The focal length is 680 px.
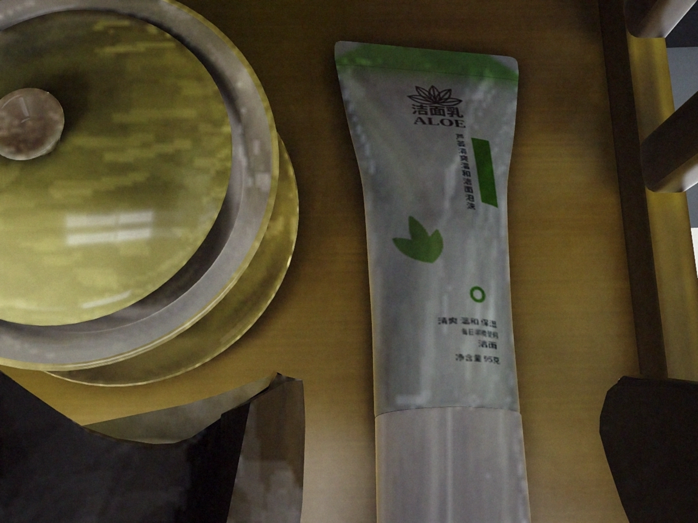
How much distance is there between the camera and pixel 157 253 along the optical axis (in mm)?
142

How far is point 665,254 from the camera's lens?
0.641 ft

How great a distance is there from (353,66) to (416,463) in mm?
120

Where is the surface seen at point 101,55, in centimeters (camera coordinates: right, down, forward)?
(-5.4, -4.5, 14.9)

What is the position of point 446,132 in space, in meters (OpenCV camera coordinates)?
(0.028, -0.037, 0.198)

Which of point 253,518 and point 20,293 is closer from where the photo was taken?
point 253,518

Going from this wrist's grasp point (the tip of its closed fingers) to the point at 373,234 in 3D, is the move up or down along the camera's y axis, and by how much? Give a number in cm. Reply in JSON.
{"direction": "up", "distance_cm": 2.4}

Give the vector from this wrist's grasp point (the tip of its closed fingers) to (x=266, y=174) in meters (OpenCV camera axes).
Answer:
(-0.034, -0.036, 0.042)

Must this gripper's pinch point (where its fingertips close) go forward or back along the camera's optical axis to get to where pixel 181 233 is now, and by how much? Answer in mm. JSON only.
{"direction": "forward", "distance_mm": 35}

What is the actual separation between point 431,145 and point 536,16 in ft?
0.24

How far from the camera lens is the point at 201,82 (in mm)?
152

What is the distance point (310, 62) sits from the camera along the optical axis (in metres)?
0.23

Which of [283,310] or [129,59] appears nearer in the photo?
[129,59]

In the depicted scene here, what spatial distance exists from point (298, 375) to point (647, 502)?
120 mm

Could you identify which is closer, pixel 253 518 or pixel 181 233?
pixel 253 518

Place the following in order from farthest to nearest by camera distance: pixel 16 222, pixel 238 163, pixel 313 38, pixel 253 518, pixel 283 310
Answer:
pixel 313 38 → pixel 283 310 → pixel 238 163 → pixel 16 222 → pixel 253 518

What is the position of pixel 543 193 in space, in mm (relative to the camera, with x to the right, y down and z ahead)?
(62, -22, 216)

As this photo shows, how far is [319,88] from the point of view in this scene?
0.733ft

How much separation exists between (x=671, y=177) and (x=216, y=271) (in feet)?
0.41

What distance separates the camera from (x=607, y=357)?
205mm

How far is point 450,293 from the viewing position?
17.0 cm

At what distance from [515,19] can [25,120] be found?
0.529 feet

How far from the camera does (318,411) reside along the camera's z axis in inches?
7.86

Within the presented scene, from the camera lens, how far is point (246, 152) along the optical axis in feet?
0.51

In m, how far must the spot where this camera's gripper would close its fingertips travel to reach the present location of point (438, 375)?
0.06

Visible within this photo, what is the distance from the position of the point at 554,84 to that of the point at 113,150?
148 mm

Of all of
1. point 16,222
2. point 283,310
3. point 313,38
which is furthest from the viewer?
point 313,38
